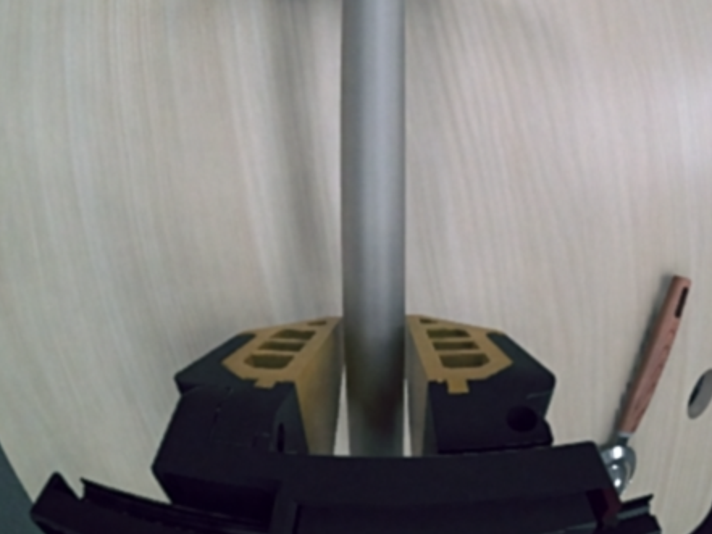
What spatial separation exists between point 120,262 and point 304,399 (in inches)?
5.35

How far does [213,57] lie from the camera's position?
0.17 metres

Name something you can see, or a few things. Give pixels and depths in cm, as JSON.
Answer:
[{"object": "wooden handled utensil", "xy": [646, 370], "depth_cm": 23.9}]

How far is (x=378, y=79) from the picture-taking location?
0.340 ft

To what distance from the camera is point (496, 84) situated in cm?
19.6

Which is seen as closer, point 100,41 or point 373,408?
point 373,408

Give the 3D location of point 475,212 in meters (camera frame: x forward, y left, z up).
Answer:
(0.206, -0.060, 0.027)

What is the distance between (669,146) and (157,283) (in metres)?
0.33

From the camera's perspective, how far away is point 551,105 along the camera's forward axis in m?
0.20

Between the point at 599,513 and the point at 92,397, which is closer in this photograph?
the point at 599,513

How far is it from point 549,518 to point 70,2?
0.837 feet

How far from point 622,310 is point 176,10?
311 millimetres

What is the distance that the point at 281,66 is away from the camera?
17.5 cm

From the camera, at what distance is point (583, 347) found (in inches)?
9.30

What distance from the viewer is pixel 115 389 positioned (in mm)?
185

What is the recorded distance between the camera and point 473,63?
0.19 meters

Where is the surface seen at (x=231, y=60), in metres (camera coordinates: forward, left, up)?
(0.170, 0.058, 0.092)

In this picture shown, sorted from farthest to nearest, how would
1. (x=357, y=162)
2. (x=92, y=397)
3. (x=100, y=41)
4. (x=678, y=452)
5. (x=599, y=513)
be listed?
(x=678, y=452), (x=92, y=397), (x=100, y=41), (x=357, y=162), (x=599, y=513)
